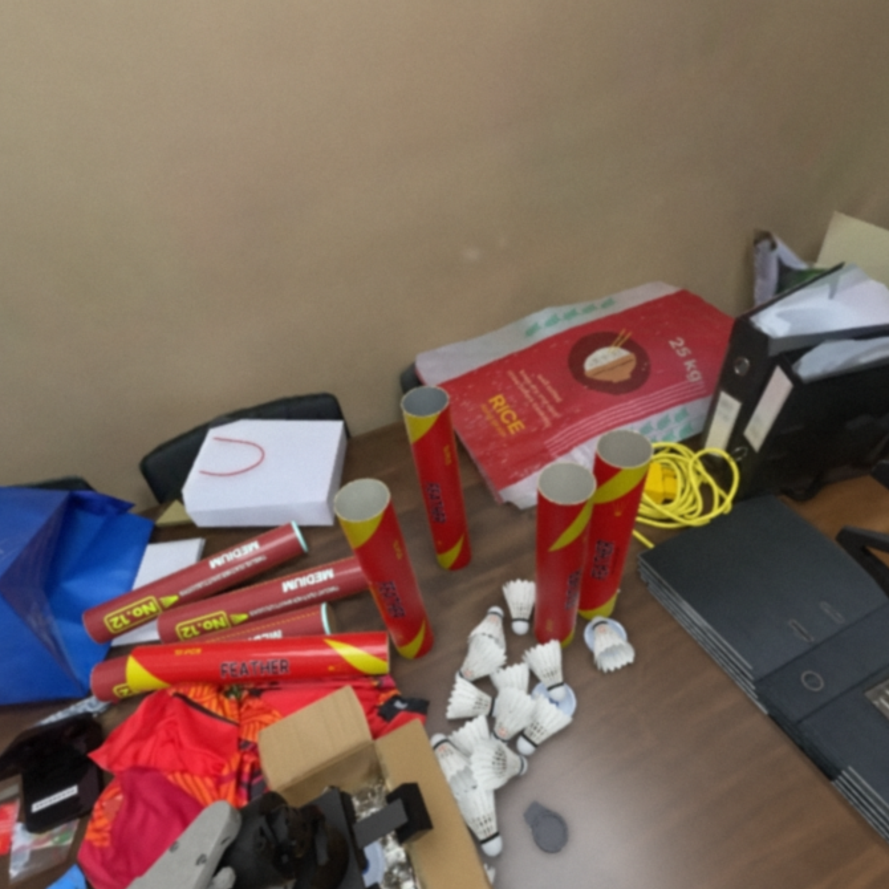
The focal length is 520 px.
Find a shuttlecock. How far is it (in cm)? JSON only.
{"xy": [552, 715], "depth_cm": 66.3}
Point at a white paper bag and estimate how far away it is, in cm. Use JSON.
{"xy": [244, 483], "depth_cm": 95.0}
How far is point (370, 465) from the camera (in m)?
1.052
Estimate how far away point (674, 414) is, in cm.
101.5
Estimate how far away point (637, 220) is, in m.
1.374
